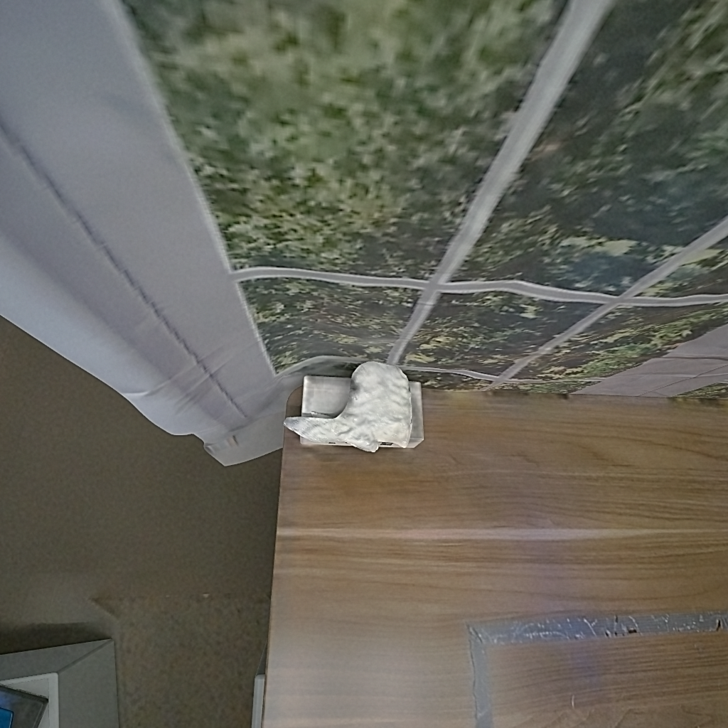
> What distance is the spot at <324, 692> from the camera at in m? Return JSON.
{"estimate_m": 0.409}
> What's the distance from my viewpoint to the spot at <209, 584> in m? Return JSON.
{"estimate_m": 1.172}
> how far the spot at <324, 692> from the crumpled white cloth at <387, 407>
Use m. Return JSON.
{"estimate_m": 0.287}
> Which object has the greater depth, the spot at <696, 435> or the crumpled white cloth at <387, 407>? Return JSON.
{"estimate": "spot at <696, 435>"}
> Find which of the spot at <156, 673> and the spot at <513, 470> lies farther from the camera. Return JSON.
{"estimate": "spot at <156, 673>"}
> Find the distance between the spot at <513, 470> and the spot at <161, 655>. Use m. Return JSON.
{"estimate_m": 1.128}
